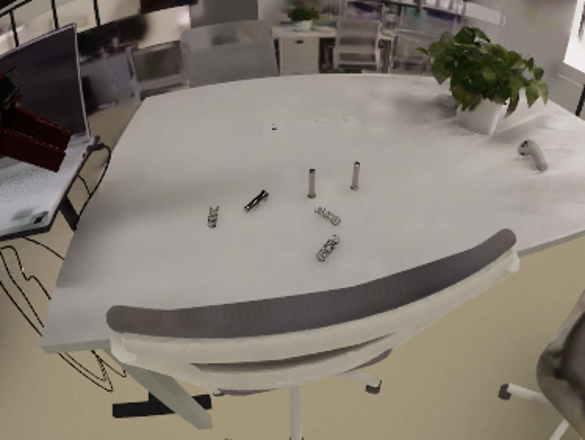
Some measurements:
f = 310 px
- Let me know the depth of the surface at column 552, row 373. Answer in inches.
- 20.4 in
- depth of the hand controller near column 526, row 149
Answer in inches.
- 29.3 in
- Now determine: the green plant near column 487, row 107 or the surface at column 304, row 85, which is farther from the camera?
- The surface at column 304, row 85
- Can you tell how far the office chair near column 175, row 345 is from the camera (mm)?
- 220 mm
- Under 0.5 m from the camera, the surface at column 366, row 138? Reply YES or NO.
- NO
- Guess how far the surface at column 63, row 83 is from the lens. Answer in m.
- 0.465 m
